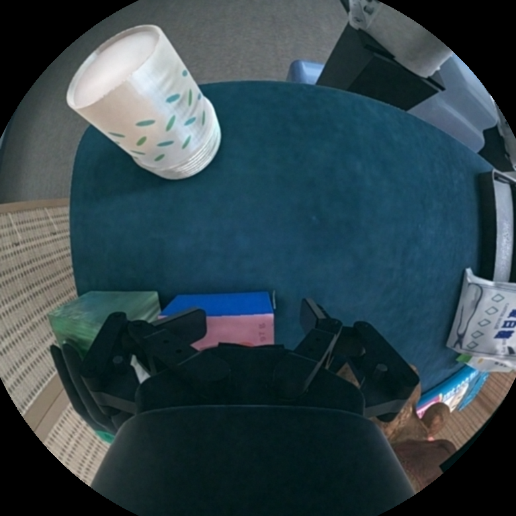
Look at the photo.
> Shift needed to aim at the spot at pixel column 435, row 305, excluding any forward motion?
25.4 cm right, 3.4 cm down
> For the next grasp on the spot at pixel column 393, row 162, shift left or shift right?
Right
> To point the jaws dead-on at the spot at pixel column 359, row 146, how much should they move horizontally and vertically in the tool frame?
10.5 cm right, 14.5 cm up
> Along the approach direction, how far is the spot at pixel column 435, row 305 past the fingertips?
2.3 cm
> wrist view, fingers at the spot at pixel column 393, row 162, up or down?
Up
> Is the gripper going to be short of the spot at pixel column 359, row 146 even after moving 4.8 cm in the direction it points? Write 1 for yes and 0 for no.
0
> Project the fingertip-to-spot at pixel column 393, row 162 vector onto the approach axis: how long is it?
2.4 cm
